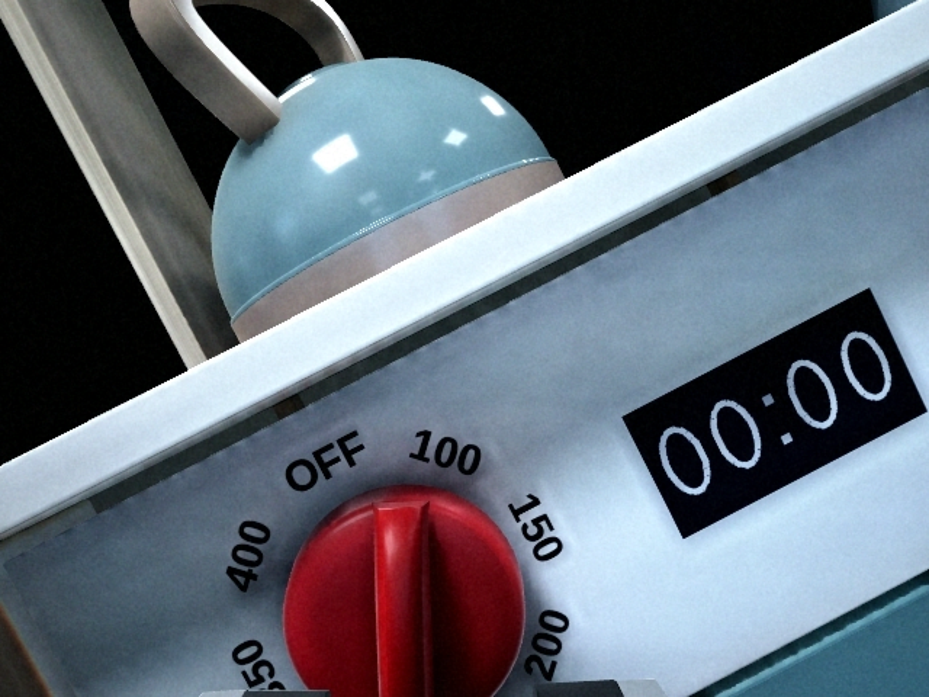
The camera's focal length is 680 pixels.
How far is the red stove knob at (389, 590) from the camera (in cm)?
10.6
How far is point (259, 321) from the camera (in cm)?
20.7
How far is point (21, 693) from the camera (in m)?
0.111
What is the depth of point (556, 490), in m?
0.115
